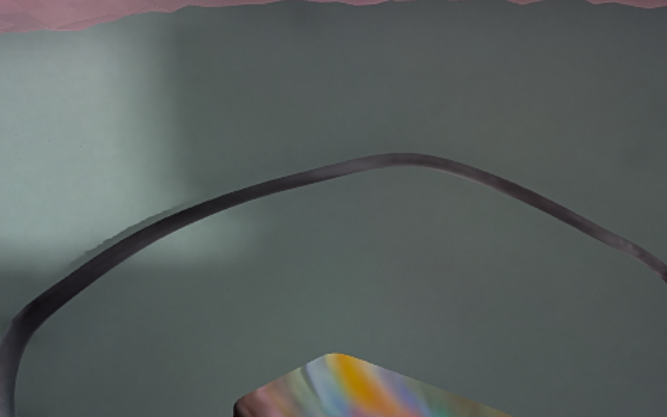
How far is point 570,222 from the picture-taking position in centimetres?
13.3

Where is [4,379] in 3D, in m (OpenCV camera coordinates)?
(-0.048, 0.025, 0.145)

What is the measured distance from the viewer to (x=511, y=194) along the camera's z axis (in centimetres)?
13.2

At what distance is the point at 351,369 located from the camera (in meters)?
0.100

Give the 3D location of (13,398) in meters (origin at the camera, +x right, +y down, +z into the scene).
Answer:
(-0.048, 0.028, 0.148)

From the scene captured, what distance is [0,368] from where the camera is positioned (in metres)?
0.144

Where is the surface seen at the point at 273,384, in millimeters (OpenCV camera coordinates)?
(-6, 18, 103)

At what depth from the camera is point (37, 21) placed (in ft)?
0.358

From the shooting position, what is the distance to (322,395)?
0.331 ft

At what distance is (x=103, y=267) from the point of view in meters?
0.134

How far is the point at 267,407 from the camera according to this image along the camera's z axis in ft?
0.340

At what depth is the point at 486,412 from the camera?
4.17 inches
